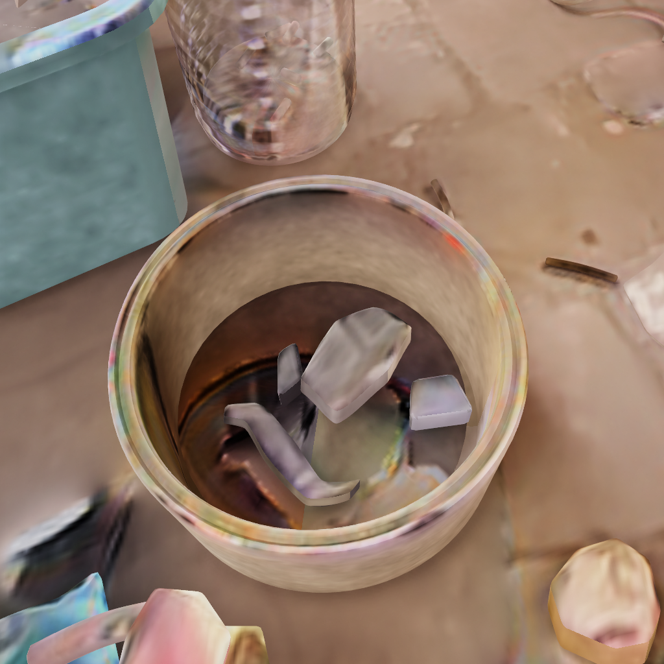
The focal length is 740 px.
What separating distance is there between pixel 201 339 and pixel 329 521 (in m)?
0.111

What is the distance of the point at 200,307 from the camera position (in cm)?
34.1

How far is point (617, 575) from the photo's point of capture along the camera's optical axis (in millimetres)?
296

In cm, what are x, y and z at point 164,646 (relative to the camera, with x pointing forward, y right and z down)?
(24.2, -5.5, 10.4)

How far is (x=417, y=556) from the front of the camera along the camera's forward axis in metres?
0.290

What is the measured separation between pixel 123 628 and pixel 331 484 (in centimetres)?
9.5

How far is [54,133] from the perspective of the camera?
0.305m

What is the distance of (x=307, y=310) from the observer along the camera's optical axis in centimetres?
35.2

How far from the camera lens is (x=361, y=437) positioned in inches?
12.61

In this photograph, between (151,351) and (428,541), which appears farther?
(151,351)

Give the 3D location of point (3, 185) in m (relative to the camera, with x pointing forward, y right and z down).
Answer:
(0.315, -0.140, -0.063)

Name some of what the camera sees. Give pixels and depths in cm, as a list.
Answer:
- pale stone [607,626]: 28.9 cm
- chunky grey scrap [350,340]: 30.9 cm
- small grey scrap [288,366]: 31.8 cm
- bent scrap strip [277,441]: 31.0 cm

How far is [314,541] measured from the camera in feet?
0.792

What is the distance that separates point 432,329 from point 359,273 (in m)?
0.047

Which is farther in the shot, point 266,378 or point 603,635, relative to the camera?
point 266,378

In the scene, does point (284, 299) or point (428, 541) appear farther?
point (284, 299)

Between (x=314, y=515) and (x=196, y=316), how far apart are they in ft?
0.350

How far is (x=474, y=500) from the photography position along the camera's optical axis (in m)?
0.269
